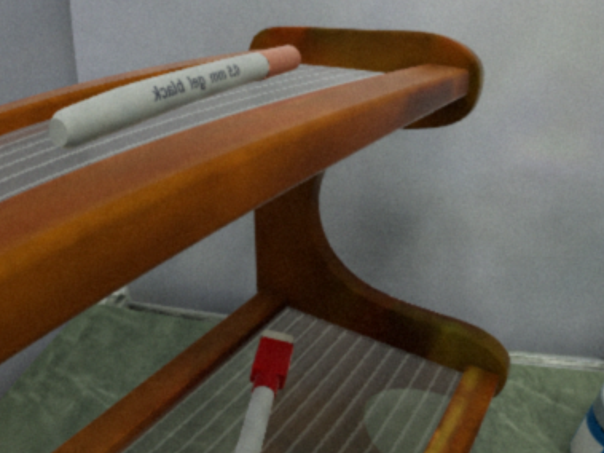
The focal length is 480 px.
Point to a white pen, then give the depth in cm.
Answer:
[219, 80], 13.3 cm

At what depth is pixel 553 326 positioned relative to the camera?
50.4 cm

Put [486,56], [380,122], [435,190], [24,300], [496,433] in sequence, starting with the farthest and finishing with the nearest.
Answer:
[435,190]
[486,56]
[496,433]
[380,122]
[24,300]

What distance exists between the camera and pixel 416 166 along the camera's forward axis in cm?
46.3

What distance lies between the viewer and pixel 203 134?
0.247ft

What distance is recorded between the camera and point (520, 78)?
0.408m

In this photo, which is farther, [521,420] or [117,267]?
[521,420]

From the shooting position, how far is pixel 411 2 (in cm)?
39.9

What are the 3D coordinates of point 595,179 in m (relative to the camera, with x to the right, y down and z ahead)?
(0.299, -0.054, 0.429)

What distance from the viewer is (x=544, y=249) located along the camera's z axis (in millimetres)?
471

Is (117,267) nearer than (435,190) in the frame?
Yes

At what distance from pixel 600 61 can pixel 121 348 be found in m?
0.556

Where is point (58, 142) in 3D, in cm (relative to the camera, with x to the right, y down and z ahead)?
(-4.9, -1.8, 8.8)

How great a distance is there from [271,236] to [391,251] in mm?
269

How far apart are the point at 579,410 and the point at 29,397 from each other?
20.94 inches

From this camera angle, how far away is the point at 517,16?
1.262ft

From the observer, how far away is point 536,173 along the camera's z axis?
44.1 cm

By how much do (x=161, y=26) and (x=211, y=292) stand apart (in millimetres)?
315
